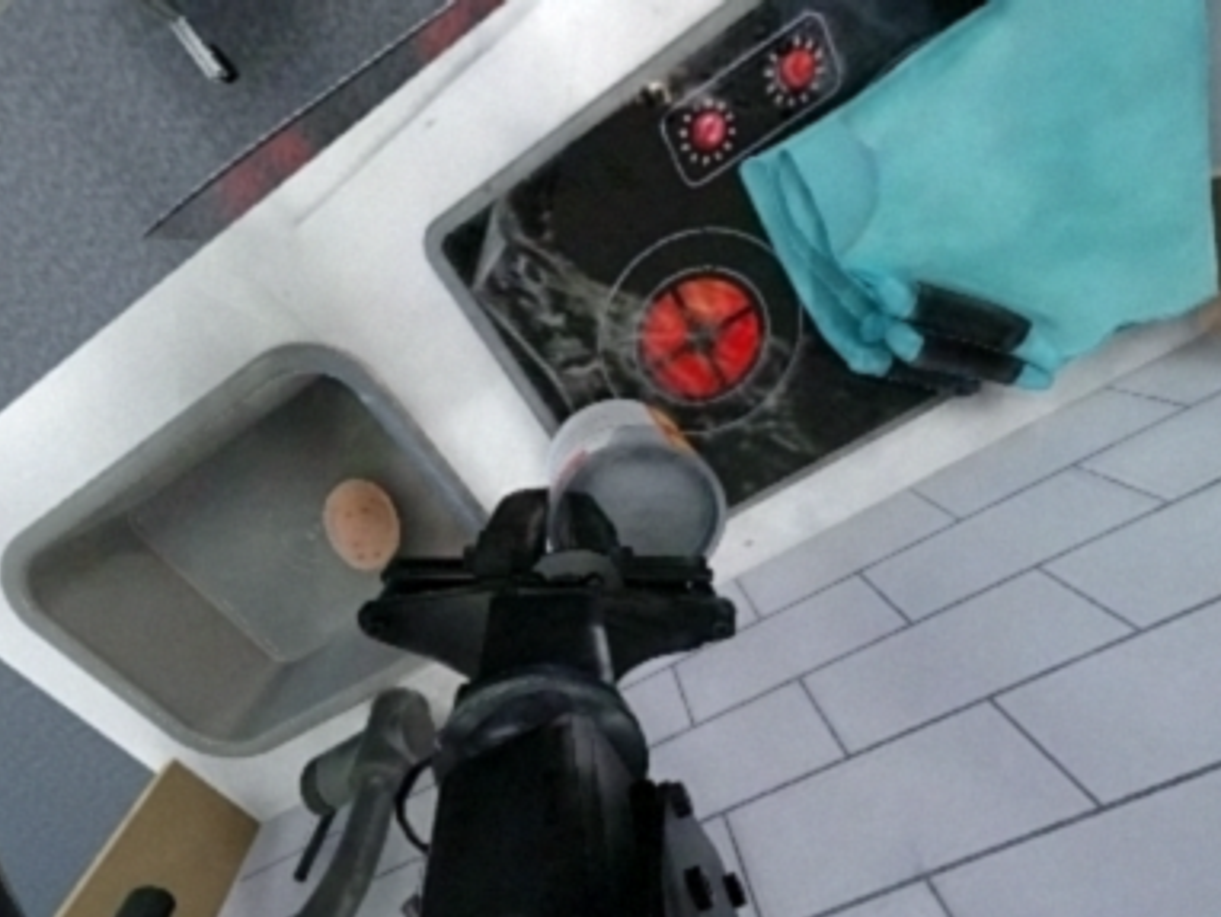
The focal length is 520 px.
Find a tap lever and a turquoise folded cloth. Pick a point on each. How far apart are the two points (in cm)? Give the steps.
Tap lever: at (321, 809), depth: about 28.3 cm
Turquoise folded cloth: at (883, 228), depth: about 20.3 cm
Gap in the image plane: about 38.3 cm
Depth gap = 28.3 - 20.3 = 8.0 cm
Straight-line distance = sqrt(gap in the image plane^2 + depth gap^2) = sqrt(38.3^2 + 8.0^2) = 39.1 cm
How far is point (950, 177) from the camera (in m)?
0.197
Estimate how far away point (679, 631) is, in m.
0.137
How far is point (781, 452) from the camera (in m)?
0.254
